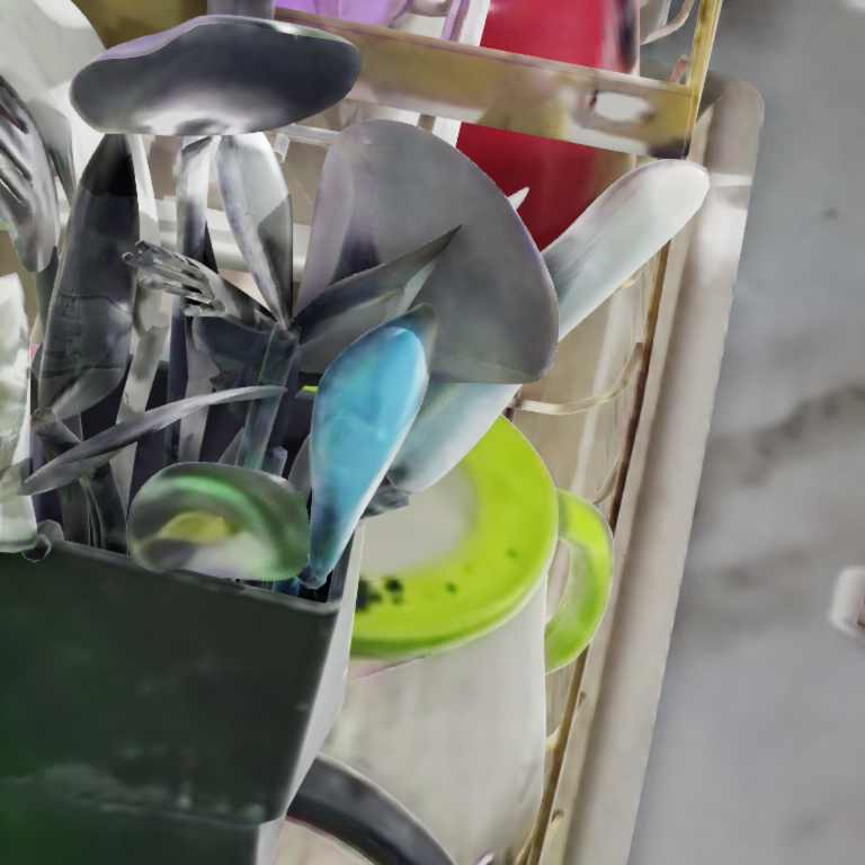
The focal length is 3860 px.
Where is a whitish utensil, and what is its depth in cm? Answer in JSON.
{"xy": [579, 251], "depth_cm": 59.2}
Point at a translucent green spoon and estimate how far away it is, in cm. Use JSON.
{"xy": [272, 528], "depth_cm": 59.4}
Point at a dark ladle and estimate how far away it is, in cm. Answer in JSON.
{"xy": [304, 70], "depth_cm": 54.7}
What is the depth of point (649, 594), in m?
0.943
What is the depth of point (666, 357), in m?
1.007
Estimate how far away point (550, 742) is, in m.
0.856
